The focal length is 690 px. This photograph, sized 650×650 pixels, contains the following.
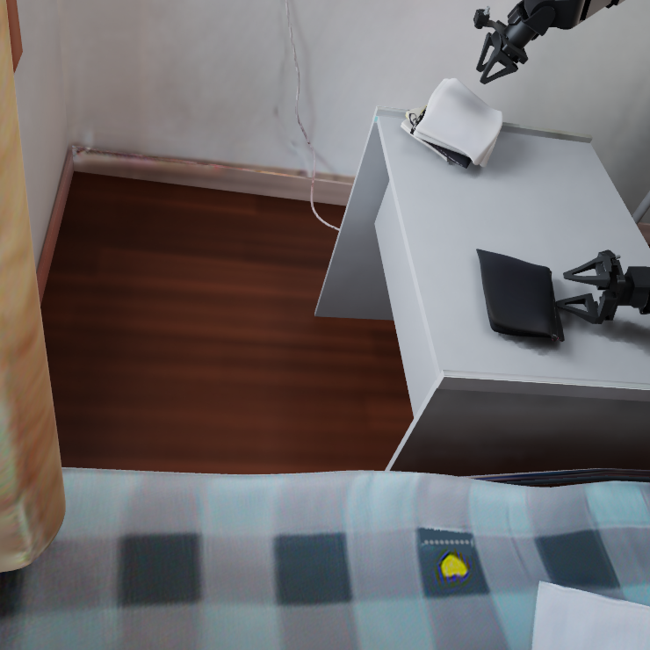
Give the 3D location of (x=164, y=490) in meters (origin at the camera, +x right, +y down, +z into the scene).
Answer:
(-0.242, 0.250, 1.035)

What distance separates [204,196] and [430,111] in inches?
44.65

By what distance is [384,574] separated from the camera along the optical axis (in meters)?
1.024

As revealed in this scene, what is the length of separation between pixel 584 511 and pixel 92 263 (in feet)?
5.316

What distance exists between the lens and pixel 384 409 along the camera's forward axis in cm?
203.1

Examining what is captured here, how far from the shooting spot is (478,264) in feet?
4.593

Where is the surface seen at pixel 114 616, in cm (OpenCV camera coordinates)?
(-27.6, 38.2, 89.2)

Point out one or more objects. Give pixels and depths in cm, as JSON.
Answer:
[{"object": "white garment", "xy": [448, 111], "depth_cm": 159.1}]

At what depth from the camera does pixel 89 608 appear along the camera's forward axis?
891 mm

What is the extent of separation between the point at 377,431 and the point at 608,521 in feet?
2.903

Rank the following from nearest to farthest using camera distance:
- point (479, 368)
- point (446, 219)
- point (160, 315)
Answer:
point (479, 368), point (446, 219), point (160, 315)

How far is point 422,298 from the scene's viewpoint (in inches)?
51.13

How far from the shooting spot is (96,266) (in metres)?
2.160

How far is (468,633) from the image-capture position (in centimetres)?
99.0

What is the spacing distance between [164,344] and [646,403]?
1.300 metres

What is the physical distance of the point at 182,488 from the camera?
3.426ft

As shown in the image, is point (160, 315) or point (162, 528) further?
point (160, 315)

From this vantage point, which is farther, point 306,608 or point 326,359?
point 326,359
